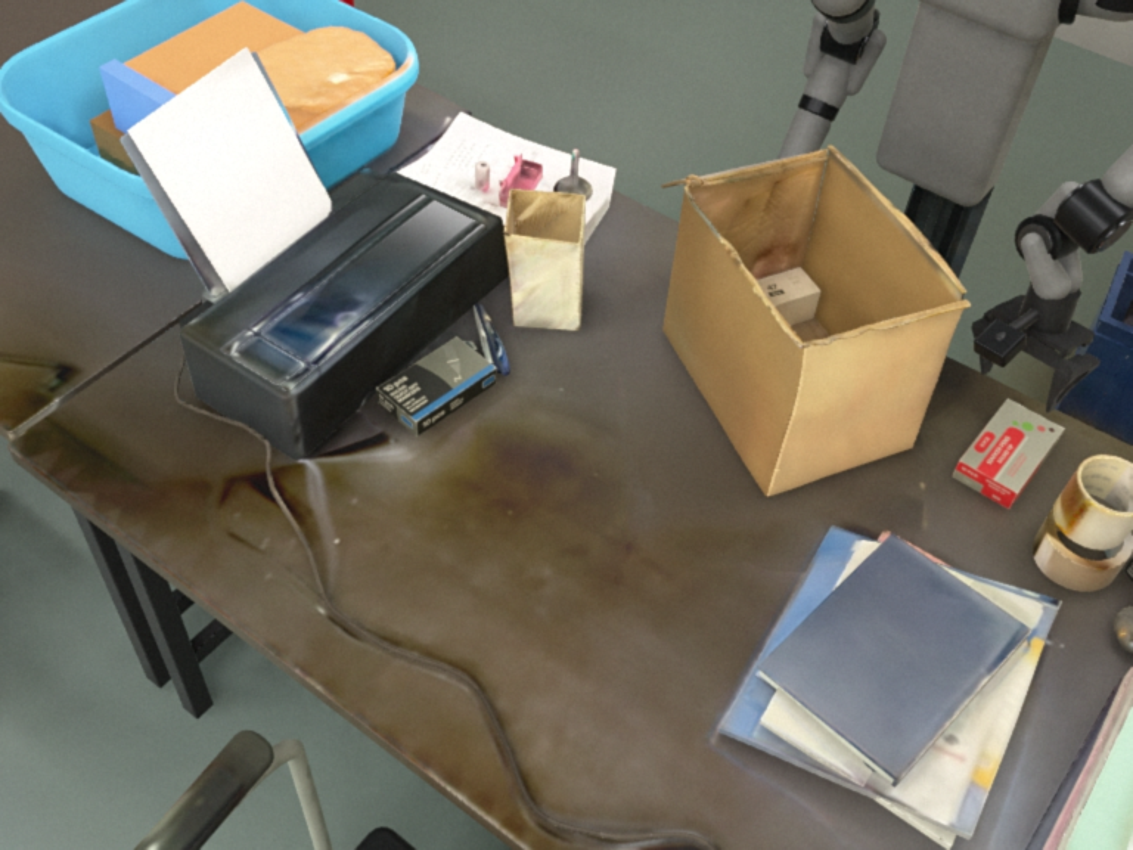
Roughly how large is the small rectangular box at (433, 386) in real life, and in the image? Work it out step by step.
Real size ≈ 14.2 cm
Opposite edges: (392, 415), (481, 355)
Size in pixels = √((481 - 392)² + (415 - 355)²) = 107 px
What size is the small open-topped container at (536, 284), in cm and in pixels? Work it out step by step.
Real size ≈ 18.2 cm
Opposite edges: (541, 327), (546, 192)
Size in pixels = √((546 - 541)² + (327 - 192)²) = 135 px
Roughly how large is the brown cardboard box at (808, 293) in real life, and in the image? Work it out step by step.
Real size ≈ 39.8 cm
Opposite edges: (763, 162), (867, 463)
Size in pixels = √((867 - 763)² + (463 - 162)²) = 318 px
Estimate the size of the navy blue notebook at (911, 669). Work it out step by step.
Real size ≈ 18.2 cm
Opposite edges: (829, 596), (960, 712)
Size in pixels = √((960 - 829)² + (712 - 596)²) = 175 px
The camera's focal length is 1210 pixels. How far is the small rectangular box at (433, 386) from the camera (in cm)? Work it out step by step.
Distance = focal length · real size / size in pixels = 1210 · 14.2 / 107 = 160.6 cm
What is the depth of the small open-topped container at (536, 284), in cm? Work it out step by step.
Distance = focal length · real size / size in pixels = 1210 · 18.2 / 135 = 163.1 cm
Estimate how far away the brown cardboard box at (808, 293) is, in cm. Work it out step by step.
Distance = focal length · real size / size in pixels = 1210 · 39.8 / 318 = 151.4 cm
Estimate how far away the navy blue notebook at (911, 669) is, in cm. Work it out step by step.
Distance = focal length · real size / size in pixels = 1210 · 18.2 / 175 = 125.8 cm
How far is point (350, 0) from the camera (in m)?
2.441
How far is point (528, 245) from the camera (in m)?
1.557
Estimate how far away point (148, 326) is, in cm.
163.6
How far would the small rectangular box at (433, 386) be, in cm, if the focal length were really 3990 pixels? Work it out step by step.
Distance = focal length · real size / size in pixels = 3990 · 14.2 / 107 = 529.5 cm
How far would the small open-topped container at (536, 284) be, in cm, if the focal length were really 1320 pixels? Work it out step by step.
Distance = focal length · real size / size in pixels = 1320 · 18.2 / 135 = 178.0 cm
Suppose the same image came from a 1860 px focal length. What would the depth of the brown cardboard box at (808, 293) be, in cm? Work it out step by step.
Distance = focal length · real size / size in pixels = 1860 · 39.8 / 318 = 232.8 cm
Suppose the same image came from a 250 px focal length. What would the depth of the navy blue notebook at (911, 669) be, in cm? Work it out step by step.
Distance = focal length · real size / size in pixels = 250 · 18.2 / 175 = 26.0 cm
